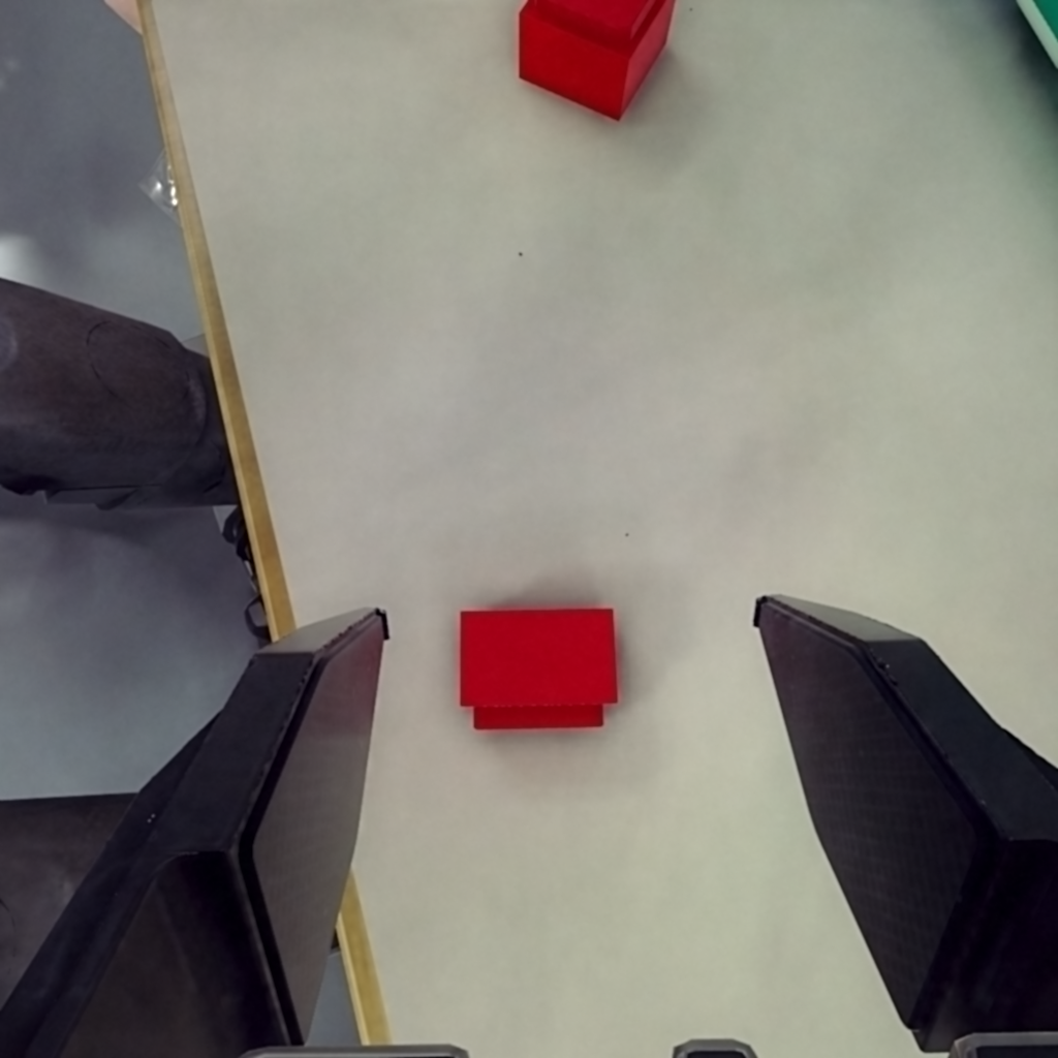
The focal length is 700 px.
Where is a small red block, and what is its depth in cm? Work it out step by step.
Location: (568, 671)
Edges: (459, 670), (616, 667)
Apparent size = √((616 − 459)² + (670 − 667)²) = 157 px
Real size ≈ 3.1 cm
Distance from the camera = focal length × real size ÷ apparent size = 700 × 3.1 ÷ 157 = 13.8 cm
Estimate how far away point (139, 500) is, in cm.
41.5
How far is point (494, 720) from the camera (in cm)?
13.6
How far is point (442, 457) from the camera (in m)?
0.16
